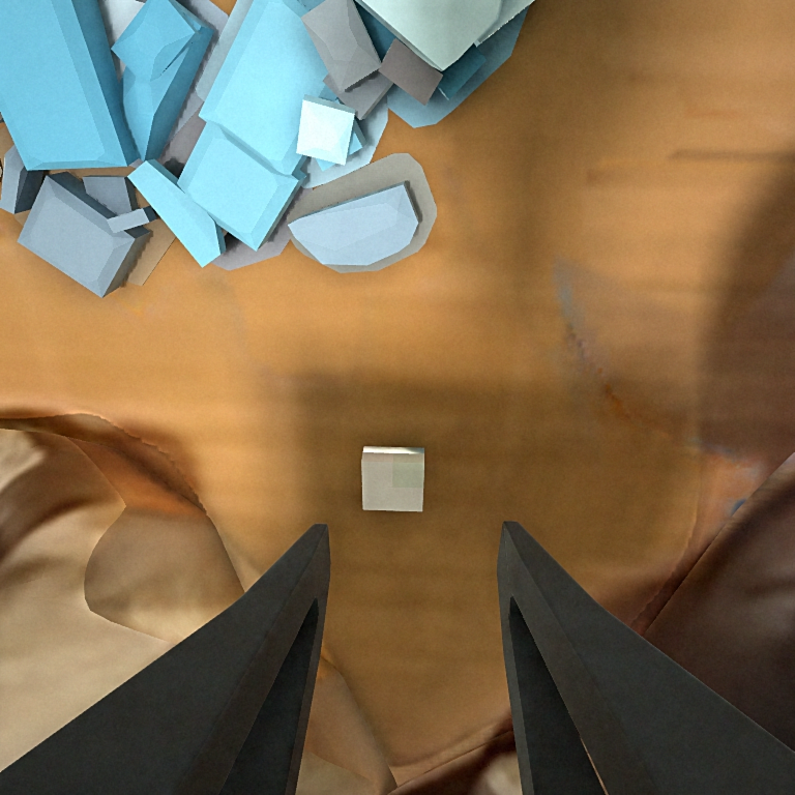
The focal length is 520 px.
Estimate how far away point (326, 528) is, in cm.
10.8
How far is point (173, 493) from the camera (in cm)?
13.7
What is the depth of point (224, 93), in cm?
8.5
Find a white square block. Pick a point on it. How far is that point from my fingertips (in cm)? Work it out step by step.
Where the fingertips would meet: pixel (413, 545), depth ~ 11.2 cm
White square block: pixel (393, 468), depth ~ 12.5 cm
Forward = object depth - fingertip depth = 12.5 - 11.2 = 1.3 cm
Right of the fingertips ~ -0.4 cm
Down from the fingertips ~ -1.5 cm
Total distance = sqrt(forward**2 + right**2 + down**2) = sqrt(1.3**2 + (-0.4)**2 + (-1.5)**2) = 2.0 cm
